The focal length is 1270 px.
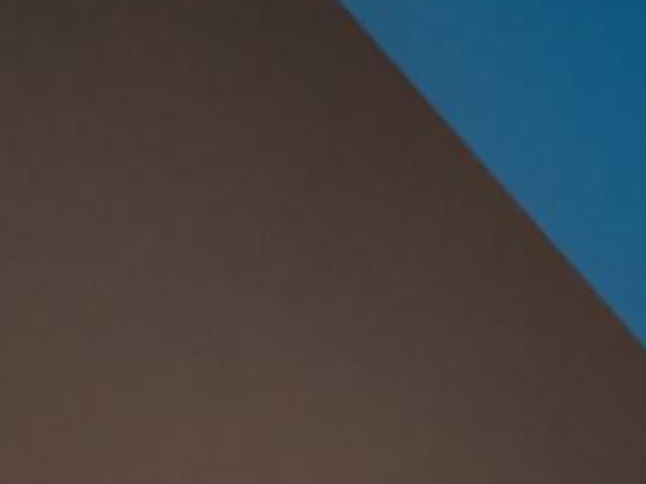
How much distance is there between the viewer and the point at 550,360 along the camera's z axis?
13.42 inches

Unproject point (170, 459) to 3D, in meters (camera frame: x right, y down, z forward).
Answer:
(-0.041, 0.059, 0.349)

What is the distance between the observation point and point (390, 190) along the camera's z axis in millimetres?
368

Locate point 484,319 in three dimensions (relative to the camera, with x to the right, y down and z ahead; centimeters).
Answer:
(4.5, 2.1, 34.9)

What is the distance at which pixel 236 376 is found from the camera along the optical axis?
0.354 metres

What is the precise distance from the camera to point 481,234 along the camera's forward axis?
35.8 cm

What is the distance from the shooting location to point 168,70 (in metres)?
0.395

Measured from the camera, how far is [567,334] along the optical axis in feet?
1.125

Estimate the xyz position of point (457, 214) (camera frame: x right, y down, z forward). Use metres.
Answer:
(0.038, -0.008, 0.362)

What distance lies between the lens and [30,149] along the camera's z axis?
39.2 centimetres

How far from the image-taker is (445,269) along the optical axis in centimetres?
35.6

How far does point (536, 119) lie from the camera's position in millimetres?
297
